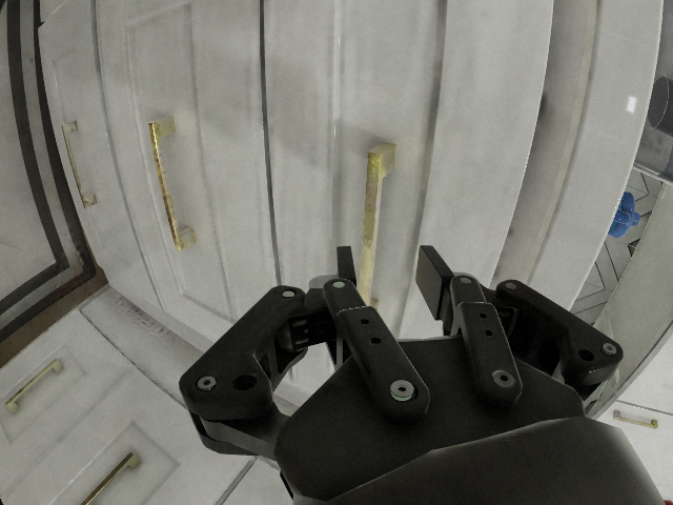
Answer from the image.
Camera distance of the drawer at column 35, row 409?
38.2 cm

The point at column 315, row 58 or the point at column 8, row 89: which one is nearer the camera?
the point at column 315, row 58

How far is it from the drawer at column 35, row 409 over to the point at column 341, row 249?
65.5 cm

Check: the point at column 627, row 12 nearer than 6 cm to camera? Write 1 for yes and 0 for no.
0

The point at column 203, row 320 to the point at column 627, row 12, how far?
54.9 cm

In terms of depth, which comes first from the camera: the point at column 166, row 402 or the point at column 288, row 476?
the point at column 288, row 476

